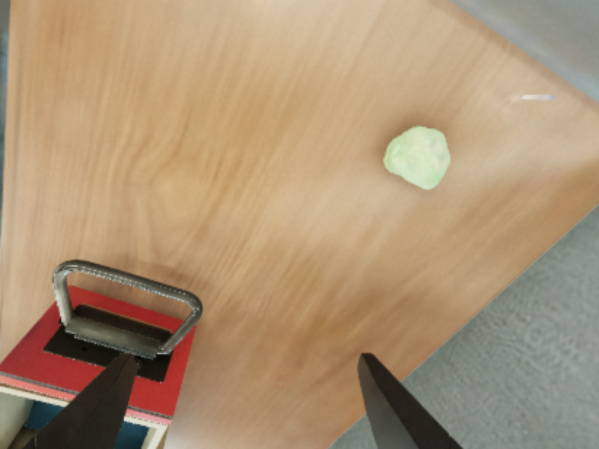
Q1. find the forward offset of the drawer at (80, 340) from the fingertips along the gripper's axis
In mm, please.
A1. around 74 millimetres

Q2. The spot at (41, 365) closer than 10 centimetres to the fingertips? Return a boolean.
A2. false

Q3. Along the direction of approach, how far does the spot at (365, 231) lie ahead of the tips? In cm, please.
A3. around 12.2 centimetres

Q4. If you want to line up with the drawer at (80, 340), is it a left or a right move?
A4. left

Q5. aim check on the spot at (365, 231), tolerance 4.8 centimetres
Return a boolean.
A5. false

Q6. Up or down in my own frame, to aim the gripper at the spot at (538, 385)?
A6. down

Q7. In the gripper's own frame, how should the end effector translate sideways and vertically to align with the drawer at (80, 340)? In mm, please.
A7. left: 124 millimetres and down: 73 millimetres

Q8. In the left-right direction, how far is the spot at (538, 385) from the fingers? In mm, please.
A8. right: 208 millimetres

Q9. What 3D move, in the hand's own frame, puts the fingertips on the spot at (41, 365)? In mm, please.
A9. left: 137 millimetres, down: 69 millimetres and forward: 51 millimetres

